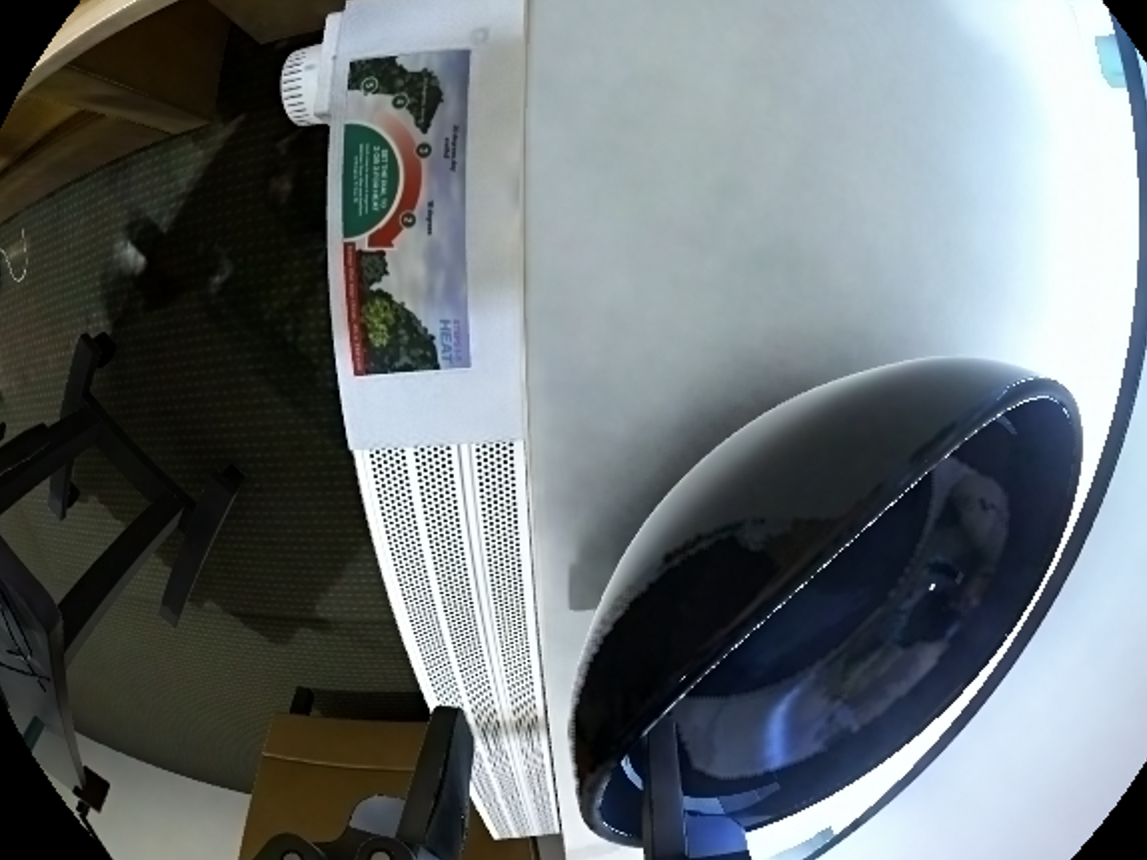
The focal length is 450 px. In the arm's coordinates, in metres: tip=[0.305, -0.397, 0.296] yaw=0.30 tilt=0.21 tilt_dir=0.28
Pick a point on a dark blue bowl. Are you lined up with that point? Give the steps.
Dark blue bowl: at (906, 561)
Spot straight below the gripper: (509, 425)
Error right in the picture ~ 0.158 m
Error up in the picture ~ -0.007 m
Picture right, in the arm's axes = (cos(yaw), sin(yaw)) = (cos(0.30), sin(0.30)) = (0.955, 0.296)
Picture up, in the arm's axes = (-sin(yaw), cos(yaw)) = (-0.296, 0.955)
Move = error right * picture right + error up * picture up = 0.158 * (0.955, 0.296) + (-0.007) * (-0.296, 0.955) = (0.153, 0.040) m
New position = tip + move = (0.305, -0.397) + (0.153, 0.040) = (0.458, -0.357) m
Distance to move = sqrt(0.153**2 + 0.040**2) = 0.158 m
Lined up (within 0.02 m)? 0.158 >= 0.02, so no
